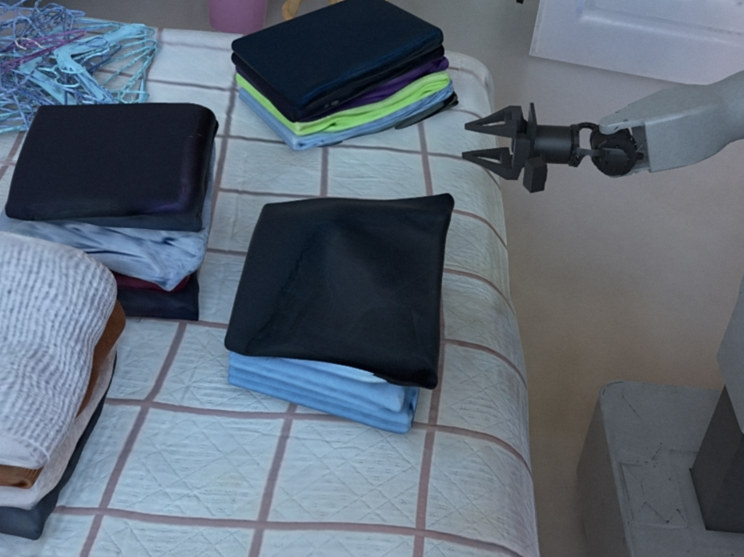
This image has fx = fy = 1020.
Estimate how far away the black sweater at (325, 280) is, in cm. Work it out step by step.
Physical span ≈ 25.4 cm
Edge pixels: (241, 272), (441, 291)
Span in the image = √((441 - 241)² + (291 - 272)²) = 201 px
Depth = focal length · physical span / span in the image = 1020 · 25.4 / 201 = 128.9 cm
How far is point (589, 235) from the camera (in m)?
2.578
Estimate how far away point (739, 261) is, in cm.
255.8
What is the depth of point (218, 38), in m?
2.086
